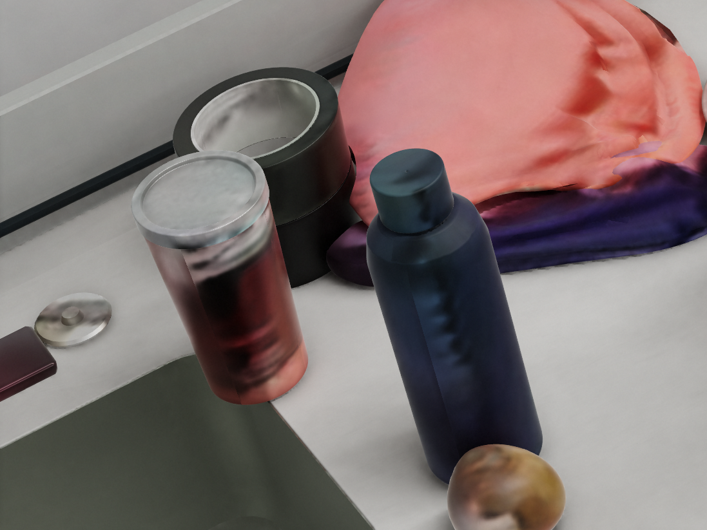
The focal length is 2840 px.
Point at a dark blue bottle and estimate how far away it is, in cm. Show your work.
Pixel: (450, 352)
Opposite edges: (394, 354), (512, 319)
Apparent span = sqrt((512 - 394)^2 + (354 - 319)^2) = 123 px
Actual span: about 7.2 cm
Depth = focal length * actual span / apparent span = 2840 * 7.2 / 123 = 166.2 cm
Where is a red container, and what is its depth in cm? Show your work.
Pixel: (251, 328)
Opposite edges: (183, 326), (291, 292)
Apparent span = sqrt((291 - 183)^2 + (326 - 292)^2) = 113 px
Actual span: about 7.1 cm
Depth = focal length * actual span / apparent span = 2840 * 7.1 / 113 = 178.4 cm
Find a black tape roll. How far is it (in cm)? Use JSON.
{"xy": [298, 186], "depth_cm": 185.9}
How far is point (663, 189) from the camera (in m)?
1.862
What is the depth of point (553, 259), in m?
1.855
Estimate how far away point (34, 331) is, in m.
1.910
